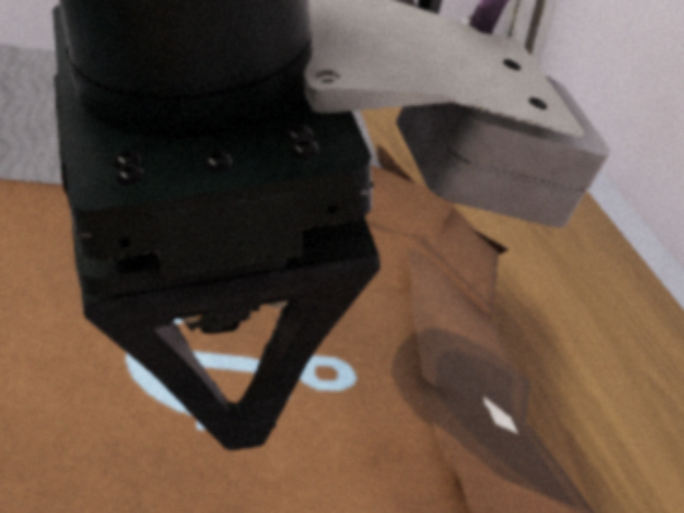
pixel (449, 284) farther than pixel (351, 19) by: 31 cm
pixel (405, 10) → pixel (449, 284) length: 31 cm
far object pixel (67, 145) vs pixel (10, 482): pixel (10, 482)
pixel (453, 491) distance from viewpoint: 46 cm
camera-to-pixel (405, 10) distance: 33 cm
d(pixel (681, 65), pixel (453, 491)): 53 cm
